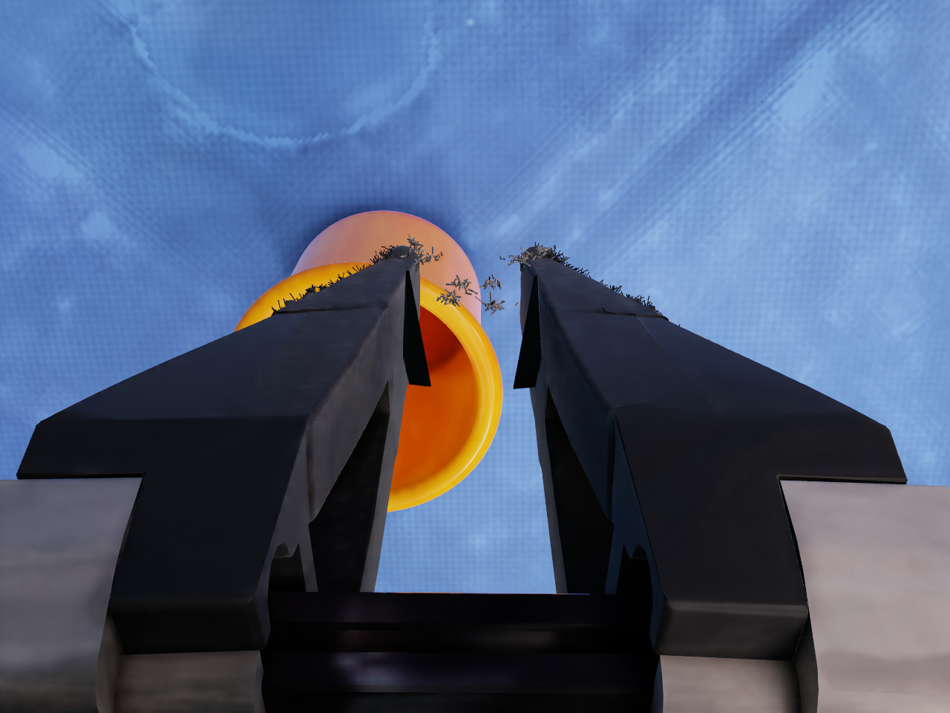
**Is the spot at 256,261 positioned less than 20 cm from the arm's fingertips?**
yes

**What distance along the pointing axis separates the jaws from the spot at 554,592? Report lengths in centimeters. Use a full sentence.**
Counting only the direction the gripper points, the spot at 554,592 is ahead of the jaw tips by 7.4 cm.

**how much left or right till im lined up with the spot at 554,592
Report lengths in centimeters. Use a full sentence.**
Lining my fingers up with the spot at 554,592 takes a sideways move of 2.6 cm right.

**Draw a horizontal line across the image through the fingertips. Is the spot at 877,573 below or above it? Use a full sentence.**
In the image, the spot at 877,573 is below the fingertips.

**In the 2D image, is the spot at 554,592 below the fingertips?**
Yes.

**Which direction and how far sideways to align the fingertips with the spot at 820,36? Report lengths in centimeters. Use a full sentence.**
Measured left/right from the fingertips, the spot at 820,36 sits 8.4 cm right.

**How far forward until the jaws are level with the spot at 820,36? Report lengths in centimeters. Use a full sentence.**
Depth-wise, along the approach, the spot at 820,36 lies in front of the fingers by 11.1 cm.

